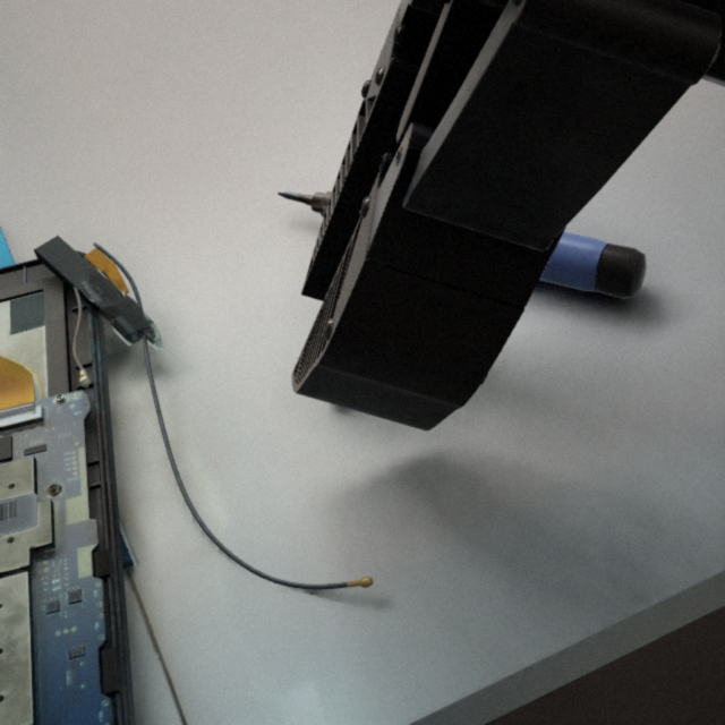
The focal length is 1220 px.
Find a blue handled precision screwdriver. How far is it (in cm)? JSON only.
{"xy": [573, 269], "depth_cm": 27.4}
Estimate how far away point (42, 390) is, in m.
0.27
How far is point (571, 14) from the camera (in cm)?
13.7
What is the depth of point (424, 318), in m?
0.20
